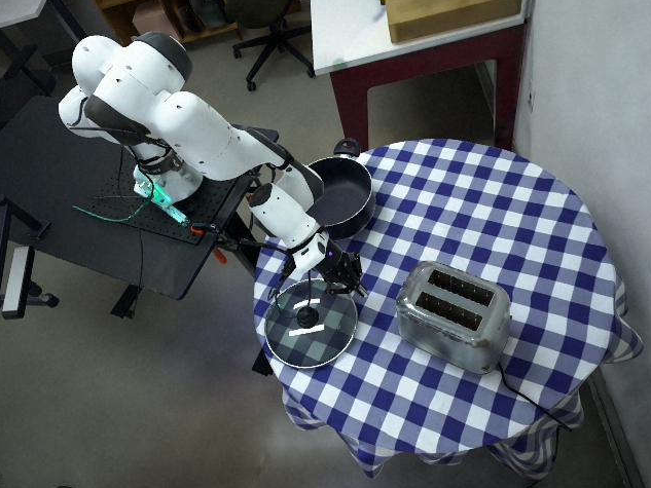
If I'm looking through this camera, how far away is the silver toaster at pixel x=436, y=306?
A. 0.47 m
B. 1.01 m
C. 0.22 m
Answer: B
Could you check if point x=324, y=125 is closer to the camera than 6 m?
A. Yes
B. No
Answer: A
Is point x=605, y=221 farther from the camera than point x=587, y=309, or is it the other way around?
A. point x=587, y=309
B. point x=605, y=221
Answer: B
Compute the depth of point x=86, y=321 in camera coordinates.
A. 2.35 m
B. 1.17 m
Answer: A
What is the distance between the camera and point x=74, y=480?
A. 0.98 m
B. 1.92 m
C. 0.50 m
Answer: B
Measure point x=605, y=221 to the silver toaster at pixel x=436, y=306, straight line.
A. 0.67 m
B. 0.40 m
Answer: A
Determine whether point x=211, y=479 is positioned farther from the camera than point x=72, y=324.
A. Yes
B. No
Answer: B
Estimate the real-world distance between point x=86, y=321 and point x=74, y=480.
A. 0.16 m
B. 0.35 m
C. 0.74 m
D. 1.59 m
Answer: C
